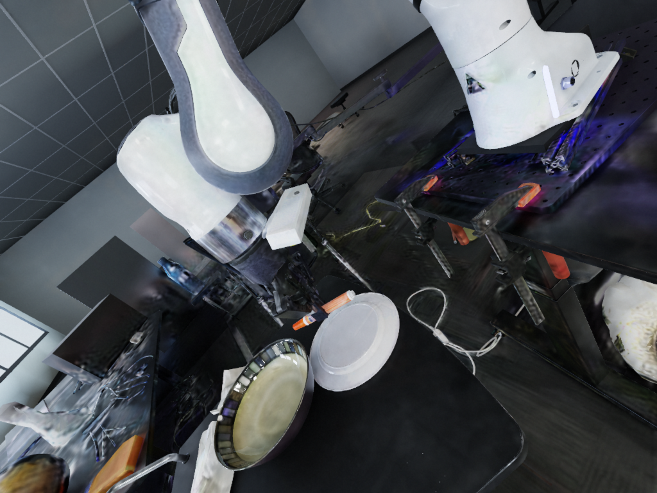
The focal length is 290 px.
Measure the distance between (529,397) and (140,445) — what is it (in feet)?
4.239

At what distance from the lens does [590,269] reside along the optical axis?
94.9 cm

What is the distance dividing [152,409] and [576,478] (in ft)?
4.586

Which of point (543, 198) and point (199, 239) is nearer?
point (199, 239)

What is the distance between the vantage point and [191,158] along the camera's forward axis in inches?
10.32

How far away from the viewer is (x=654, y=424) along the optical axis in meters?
0.657

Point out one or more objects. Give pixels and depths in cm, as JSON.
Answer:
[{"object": "bowl", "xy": [285, 382], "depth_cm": 52.7}, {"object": "orange marker", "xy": [329, 305], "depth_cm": 47.1}, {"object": "white plate", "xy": [370, 322], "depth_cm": 49.5}]

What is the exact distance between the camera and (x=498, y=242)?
0.424 meters

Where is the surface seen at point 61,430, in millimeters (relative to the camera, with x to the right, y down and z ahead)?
(-1309, 901, 1424)

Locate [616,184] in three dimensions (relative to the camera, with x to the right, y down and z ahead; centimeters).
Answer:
(35.1, -7.5, 35.4)

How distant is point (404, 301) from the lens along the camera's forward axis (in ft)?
4.935

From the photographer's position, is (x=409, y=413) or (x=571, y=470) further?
(x=571, y=470)

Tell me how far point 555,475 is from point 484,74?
3.182 ft

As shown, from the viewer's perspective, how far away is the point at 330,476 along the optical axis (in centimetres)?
36.8

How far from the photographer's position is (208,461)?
0.508m

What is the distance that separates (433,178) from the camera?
0.595m

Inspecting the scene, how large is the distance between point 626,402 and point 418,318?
0.730 m

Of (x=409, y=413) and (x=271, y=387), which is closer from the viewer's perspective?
(x=409, y=413)
